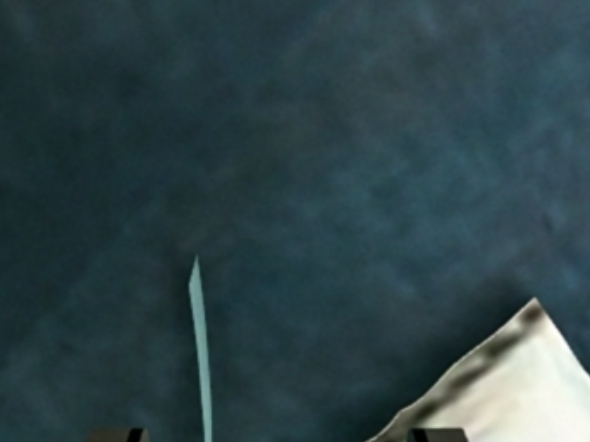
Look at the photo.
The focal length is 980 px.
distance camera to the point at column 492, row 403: 0.204 meters
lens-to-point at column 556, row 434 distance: 0.201 meters
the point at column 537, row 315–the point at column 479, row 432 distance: 0.027 meters
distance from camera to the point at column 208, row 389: 0.213 meters
